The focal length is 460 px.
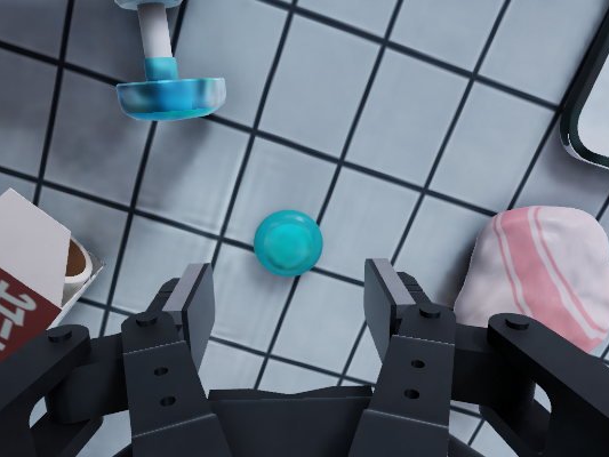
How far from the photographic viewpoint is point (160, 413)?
7.2 centimetres

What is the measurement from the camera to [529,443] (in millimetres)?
98

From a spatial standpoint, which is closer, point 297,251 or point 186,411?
point 186,411

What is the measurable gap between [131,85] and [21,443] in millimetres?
98

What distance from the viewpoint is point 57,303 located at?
15.6cm

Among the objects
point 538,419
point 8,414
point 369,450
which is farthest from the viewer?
point 538,419

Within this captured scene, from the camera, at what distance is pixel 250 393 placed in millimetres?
87

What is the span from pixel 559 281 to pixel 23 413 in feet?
0.59

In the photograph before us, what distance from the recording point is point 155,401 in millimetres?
74

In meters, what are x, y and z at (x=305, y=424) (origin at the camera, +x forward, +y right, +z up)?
(0.078, 0.000, -0.033)

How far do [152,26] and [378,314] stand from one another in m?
0.11

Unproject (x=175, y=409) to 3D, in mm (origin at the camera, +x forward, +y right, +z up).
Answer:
(72, -20, -29)

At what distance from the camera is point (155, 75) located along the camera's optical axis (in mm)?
144

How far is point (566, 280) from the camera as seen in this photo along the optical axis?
18.3cm

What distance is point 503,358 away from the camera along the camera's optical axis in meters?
0.10

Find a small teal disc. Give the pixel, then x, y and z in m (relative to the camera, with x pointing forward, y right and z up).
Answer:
(281, 231), at (0.188, -0.009, -0.001)

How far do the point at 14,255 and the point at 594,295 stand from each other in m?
0.21

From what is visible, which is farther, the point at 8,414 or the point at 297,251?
the point at 297,251
